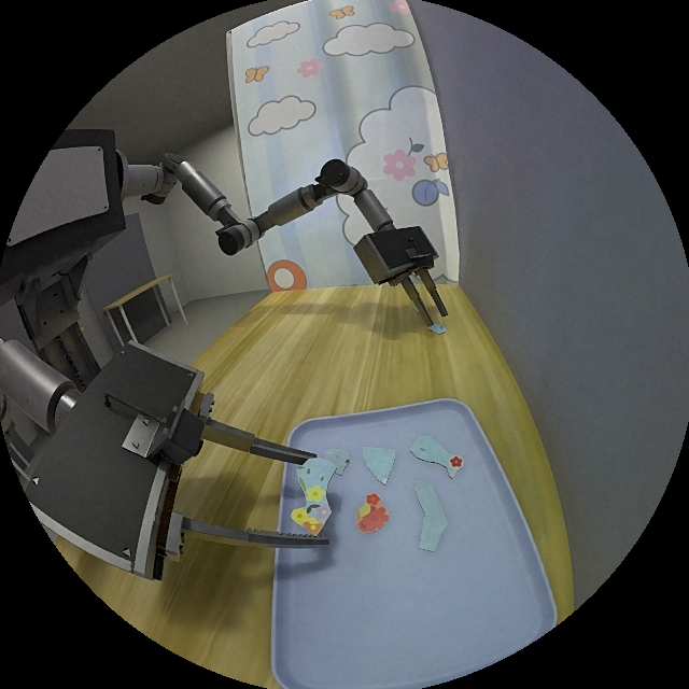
the point at [136, 509] ↔ the light blue tray at [370, 585] distance - 16.9 cm
the light blue tray at [370, 585]-the point at [157, 490] closer to camera - the point at [157, 490]
farther-by the point at [382, 496] vs the point at [367, 589] - 7.3 cm
measured distance the point at [379, 610] to the point at [157, 490] - 17.3 cm
range the point at [382, 496] to the point at [248, 434] - 13.2 cm
camera-to-point at [379, 610] distance - 9.9 cm
depth separation the point at [248, 434] to the point at [355, 420] - 10.5 cm
the point at [136, 509] z-depth - 6.8 cm
